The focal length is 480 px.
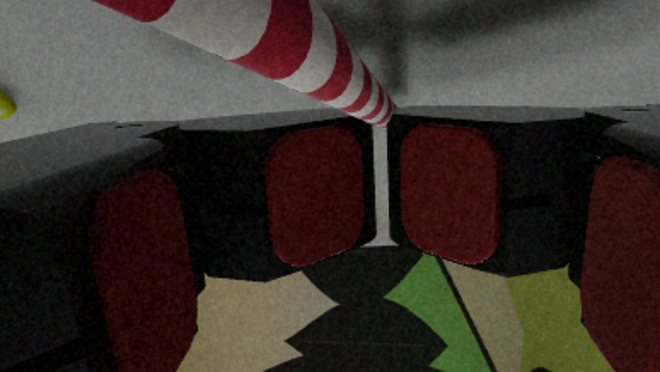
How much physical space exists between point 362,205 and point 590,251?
0.07 meters

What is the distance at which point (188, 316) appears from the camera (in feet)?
0.30

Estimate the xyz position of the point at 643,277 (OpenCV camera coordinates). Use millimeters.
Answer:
(45, 13, 63)

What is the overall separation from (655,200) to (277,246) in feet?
0.27

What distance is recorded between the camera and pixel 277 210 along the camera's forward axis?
11.5 centimetres

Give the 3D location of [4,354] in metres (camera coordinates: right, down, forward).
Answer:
(-0.036, 0.019, 0.057)

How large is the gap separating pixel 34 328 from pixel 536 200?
101mm

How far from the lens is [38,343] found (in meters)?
0.06

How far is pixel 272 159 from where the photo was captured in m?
0.11

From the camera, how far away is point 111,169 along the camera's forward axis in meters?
0.07

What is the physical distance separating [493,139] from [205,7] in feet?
0.30

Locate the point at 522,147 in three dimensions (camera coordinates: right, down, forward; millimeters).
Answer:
(44, -8, 104)

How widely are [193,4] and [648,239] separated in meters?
0.07

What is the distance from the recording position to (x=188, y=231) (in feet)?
0.38

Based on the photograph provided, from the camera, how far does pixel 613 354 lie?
7.2 centimetres

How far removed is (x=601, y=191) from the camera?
7.7 centimetres

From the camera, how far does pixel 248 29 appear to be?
0.03 m
